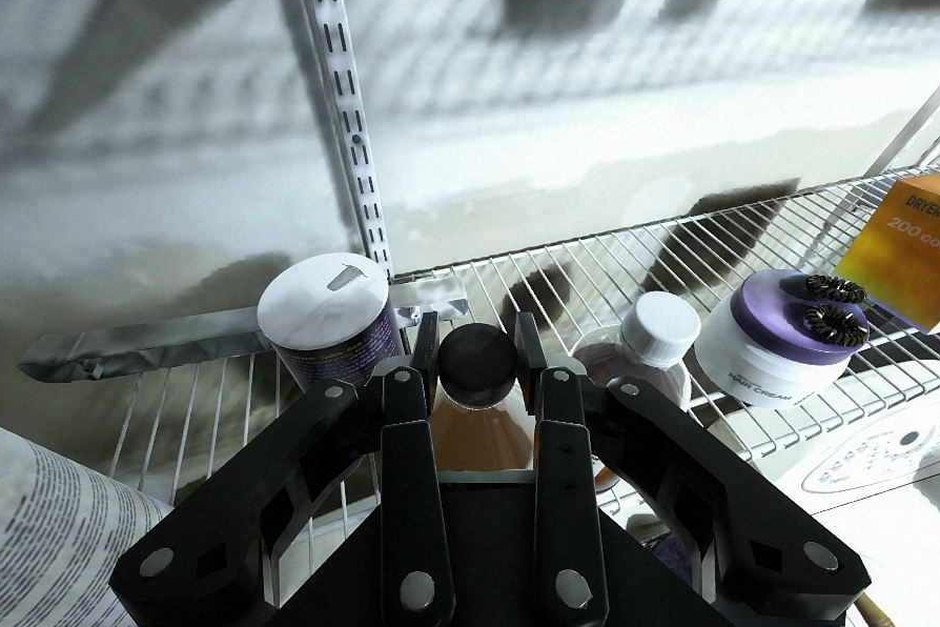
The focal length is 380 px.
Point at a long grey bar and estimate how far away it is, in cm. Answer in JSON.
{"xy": [95, 347], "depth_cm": 35.0}
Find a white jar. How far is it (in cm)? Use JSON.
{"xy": [734, 360], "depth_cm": 33.1}
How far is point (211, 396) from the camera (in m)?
0.547
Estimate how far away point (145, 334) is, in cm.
36.0
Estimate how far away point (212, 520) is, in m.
0.075
